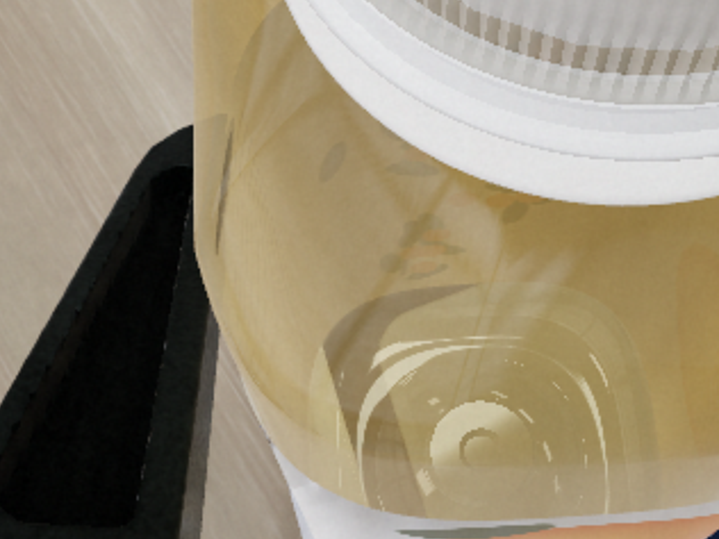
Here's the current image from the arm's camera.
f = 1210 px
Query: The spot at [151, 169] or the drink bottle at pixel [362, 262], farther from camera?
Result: the spot at [151, 169]
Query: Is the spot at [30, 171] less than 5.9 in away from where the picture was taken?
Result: no
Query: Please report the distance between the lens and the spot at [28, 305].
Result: 13.1 in
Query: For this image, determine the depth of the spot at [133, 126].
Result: 13.7 in
